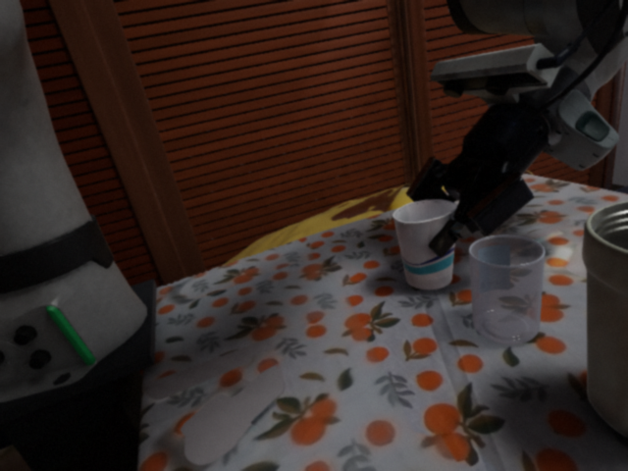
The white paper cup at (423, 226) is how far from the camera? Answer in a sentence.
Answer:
The distance from the camera to the white paper cup at (423, 226) is 15.4 inches.
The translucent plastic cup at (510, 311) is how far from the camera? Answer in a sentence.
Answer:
The distance from the camera to the translucent plastic cup at (510, 311) is 12.3 inches.
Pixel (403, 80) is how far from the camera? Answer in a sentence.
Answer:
The distance from the camera to pixel (403, 80) is 41.9 inches.
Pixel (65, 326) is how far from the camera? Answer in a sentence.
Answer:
The distance from the camera to pixel (65, 326) is 14.7 inches.
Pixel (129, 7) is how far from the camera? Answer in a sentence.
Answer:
The distance from the camera to pixel (129, 7) is 32.4 inches.
